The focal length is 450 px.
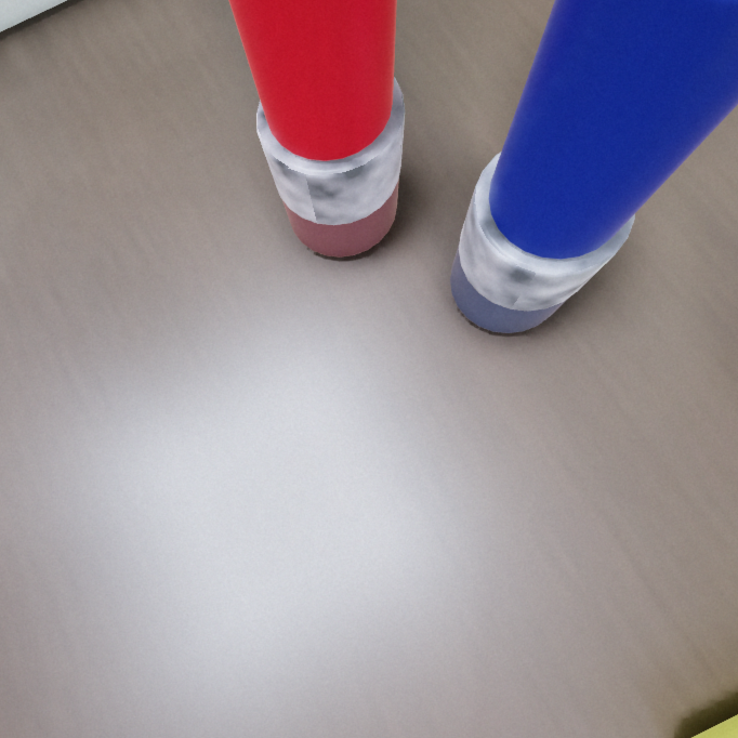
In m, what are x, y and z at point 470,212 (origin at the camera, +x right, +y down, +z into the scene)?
(0.014, -0.022, 0.066)

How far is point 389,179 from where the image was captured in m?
0.075

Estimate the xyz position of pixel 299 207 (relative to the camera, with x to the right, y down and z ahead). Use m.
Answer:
(-0.012, -0.027, 0.076)

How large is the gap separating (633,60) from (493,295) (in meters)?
0.040

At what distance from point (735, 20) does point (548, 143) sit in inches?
0.64

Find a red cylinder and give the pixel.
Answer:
[319, 211]

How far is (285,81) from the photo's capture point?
0.176 feet

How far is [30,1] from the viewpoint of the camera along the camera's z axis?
0.351 ft

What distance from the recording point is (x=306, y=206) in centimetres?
7.5

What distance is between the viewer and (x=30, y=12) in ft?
0.356

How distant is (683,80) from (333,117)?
1.49 inches

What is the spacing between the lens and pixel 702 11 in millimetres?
30

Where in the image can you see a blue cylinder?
[539,285]

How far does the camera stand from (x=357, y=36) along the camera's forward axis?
1.95 inches

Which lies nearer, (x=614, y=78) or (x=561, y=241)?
(x=614, y=78)

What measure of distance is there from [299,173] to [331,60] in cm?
1.8

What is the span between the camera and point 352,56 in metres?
0.051
